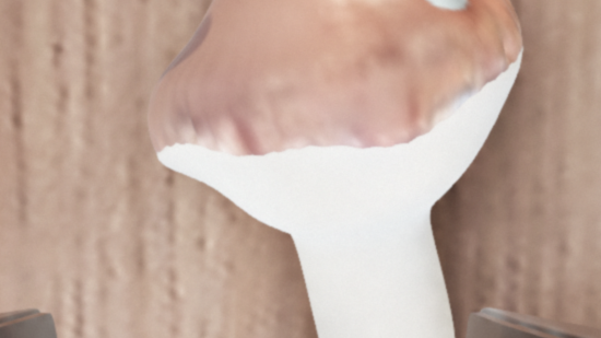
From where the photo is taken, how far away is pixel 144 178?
187 millimetres

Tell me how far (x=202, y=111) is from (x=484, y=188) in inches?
2.46

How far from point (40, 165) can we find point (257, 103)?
5.9cm

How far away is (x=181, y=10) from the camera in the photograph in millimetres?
182

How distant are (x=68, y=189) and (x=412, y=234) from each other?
0.061 metres

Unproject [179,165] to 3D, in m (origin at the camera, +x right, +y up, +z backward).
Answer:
(-0.018, 0.000, -0.161)

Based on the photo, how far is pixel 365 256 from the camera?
0.527 feet

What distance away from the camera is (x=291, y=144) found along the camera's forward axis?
144 millimetres

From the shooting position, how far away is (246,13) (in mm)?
147

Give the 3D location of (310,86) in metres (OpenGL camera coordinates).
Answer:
(0.001, 0.010, -0.140)

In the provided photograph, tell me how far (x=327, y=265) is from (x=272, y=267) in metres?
0.030

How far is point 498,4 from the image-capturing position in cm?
15.1

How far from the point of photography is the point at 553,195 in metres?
0.191

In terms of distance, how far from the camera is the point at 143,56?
0.183 meters

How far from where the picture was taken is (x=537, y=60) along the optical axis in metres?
0.186

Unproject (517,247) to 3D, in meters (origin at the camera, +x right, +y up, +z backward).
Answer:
(0.038, -0.014, -0.192)

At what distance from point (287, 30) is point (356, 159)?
0.062 ft
